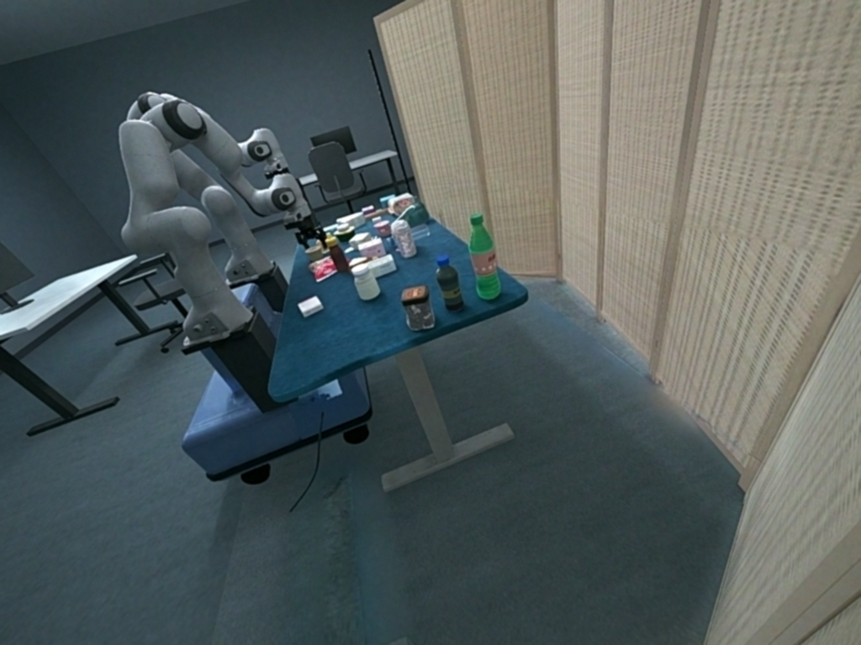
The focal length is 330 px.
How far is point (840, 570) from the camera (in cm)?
26.5
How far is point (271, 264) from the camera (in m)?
1.561
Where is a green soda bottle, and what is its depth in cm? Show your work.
Position in the image: (486, 280)
Edges: (477, 225), (491, 298)
Apparent size = sqrt((491 - 477)^2 + (298 - 225)^2) = 74 px
Real size: about 19.6 cm
Depth = focal length * real size / apparent size = 330 * 19.6 / 74 = 87.4 cm
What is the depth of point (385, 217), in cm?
186.9
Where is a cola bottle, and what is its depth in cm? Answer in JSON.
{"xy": [452, 284], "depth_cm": 83.3}
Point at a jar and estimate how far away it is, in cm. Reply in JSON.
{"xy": [414, 316], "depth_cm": 82.7}
